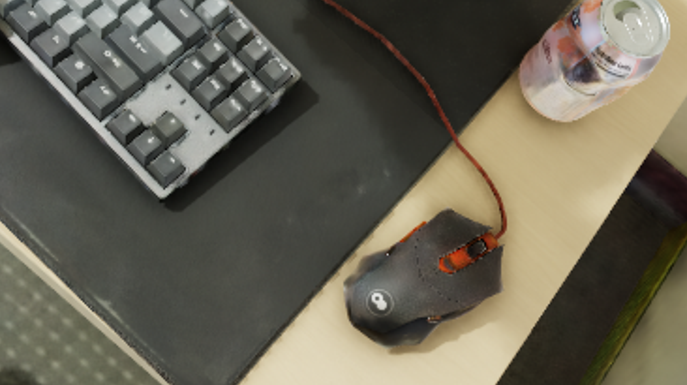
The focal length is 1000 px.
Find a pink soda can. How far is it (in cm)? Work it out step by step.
Pixel: (582, 77)
Opposite edges: (528, 101), (662, 5)
Span in the image = sqrt((662 - 528)^2 + (101 - 5)^2) = 165 px
Actual span: about 12.4 cm
Depth = focal length * actual span / span in the image = 1000 * 12.4 / 165 = 75.2 cm
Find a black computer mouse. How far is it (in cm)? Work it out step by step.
Pixel: (436, 292)
Opposite edges: (399, 240), (450, 319)
Span in the image = sqrt((450 - 399)^2 + (319 - 240)^2) = 94 px
Actual span: about 6.2 cm
Depth = focal length * actual span / span in the image = 1000 * 6.2 / 94 = 66.0 cm
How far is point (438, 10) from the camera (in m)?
0.79
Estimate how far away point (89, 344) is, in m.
1.37
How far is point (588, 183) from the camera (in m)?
0.77
